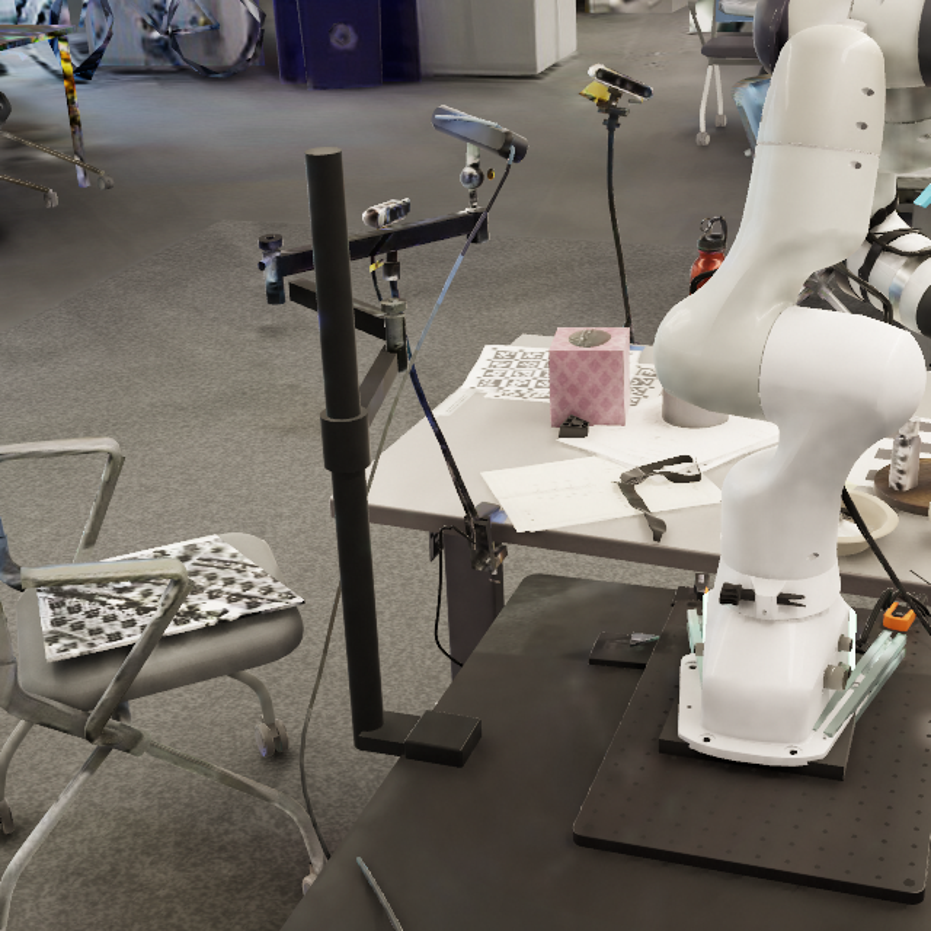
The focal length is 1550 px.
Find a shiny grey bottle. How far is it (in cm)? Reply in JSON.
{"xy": [904, 451], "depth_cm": 207.3}
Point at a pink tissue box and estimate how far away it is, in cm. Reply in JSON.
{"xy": [582, 390], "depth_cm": 236.5}
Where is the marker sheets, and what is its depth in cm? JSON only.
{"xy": [531, 381], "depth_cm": 258.0}
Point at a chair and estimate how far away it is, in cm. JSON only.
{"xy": [56, 684], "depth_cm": 229.5}
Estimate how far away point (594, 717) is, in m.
1.548
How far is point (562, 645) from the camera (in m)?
1.683
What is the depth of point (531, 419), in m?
2.435
